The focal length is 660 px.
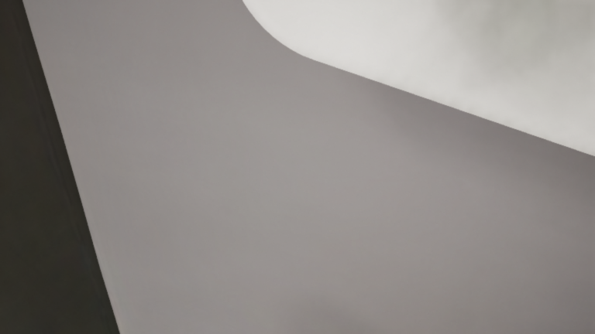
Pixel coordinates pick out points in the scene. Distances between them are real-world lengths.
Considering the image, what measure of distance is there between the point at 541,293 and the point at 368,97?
0.458ft

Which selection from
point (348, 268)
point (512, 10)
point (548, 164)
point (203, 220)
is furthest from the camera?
point (203, 220)

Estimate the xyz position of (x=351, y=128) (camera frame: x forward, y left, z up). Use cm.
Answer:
(34.7, -2.8, 2.0)

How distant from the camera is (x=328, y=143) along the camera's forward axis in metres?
0.360

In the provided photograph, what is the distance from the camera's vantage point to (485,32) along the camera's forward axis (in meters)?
0.182

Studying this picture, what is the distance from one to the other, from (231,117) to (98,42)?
0.321 ft

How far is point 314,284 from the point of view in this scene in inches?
17.11

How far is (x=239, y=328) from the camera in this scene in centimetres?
50.8

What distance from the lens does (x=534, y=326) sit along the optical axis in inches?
14.32

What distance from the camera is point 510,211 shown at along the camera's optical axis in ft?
1.078

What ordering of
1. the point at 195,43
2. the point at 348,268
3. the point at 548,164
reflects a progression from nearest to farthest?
the point at 548,164
the point at 195,43
the point at 348,268

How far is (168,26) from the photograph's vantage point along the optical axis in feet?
1.209

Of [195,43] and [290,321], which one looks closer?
[195,43]

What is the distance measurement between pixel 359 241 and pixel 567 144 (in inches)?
8.31

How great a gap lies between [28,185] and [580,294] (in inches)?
22.92

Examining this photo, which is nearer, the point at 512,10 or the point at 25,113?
the point at 512,10

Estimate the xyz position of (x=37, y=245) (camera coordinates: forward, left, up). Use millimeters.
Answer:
(752, 297, -90)

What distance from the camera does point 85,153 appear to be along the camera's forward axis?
47.5 cm

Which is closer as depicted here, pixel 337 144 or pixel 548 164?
pixel 548 164

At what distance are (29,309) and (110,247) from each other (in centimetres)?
30.1

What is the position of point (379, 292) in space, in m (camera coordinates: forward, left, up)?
(0.409, -0.051, -0.078)

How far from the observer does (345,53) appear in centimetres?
20.8

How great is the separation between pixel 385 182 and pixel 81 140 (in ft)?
0.760
